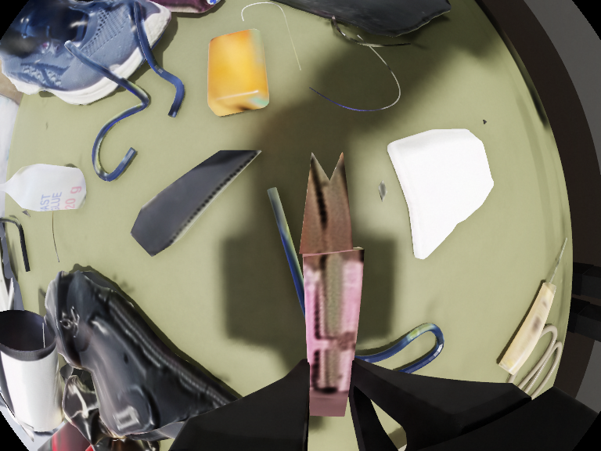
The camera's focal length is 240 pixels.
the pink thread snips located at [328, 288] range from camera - 3 in
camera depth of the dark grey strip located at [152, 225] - 6 in
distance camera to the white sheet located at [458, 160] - 6 in
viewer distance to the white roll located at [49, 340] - 5 in
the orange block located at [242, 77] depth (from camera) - 5 in
